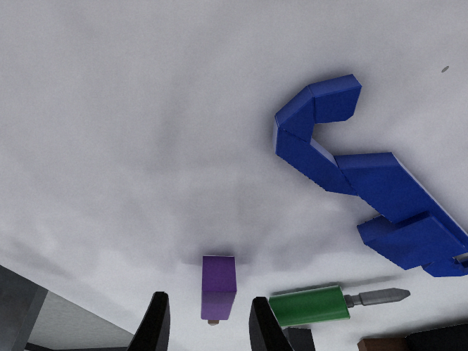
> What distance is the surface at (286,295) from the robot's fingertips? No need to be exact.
6 cm
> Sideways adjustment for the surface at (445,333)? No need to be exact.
19 cm right
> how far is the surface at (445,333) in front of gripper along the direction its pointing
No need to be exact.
4 cm
